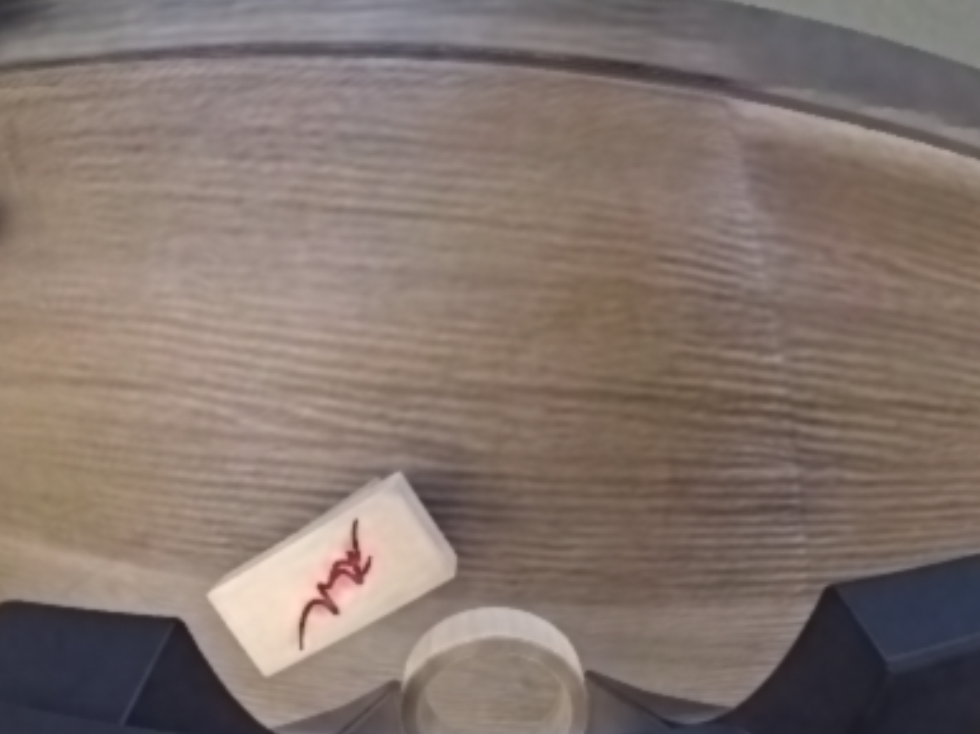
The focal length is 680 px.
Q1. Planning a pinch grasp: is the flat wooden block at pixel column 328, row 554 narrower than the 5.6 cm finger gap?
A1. yes

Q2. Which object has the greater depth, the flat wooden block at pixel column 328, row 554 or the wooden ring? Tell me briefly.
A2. It's the flat wooden block.

